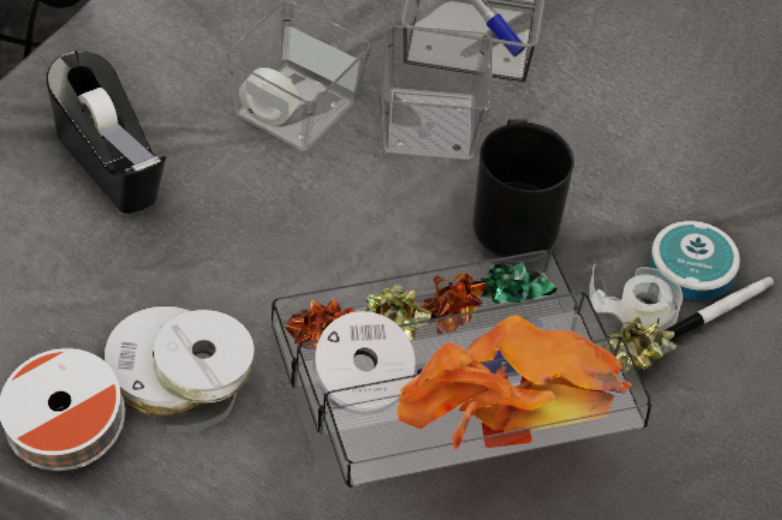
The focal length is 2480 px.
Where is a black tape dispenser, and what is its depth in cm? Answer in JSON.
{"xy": [116, 171], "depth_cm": 217.9}
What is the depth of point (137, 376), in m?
2.05
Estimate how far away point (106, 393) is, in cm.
201.4
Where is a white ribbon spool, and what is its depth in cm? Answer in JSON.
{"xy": [219, 377], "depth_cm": 203.4}
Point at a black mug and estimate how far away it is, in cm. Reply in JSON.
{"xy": [526, 175], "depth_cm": 222.3}
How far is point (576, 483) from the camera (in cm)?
203.9
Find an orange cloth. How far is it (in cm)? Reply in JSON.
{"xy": [557, 390], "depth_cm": 193.9}
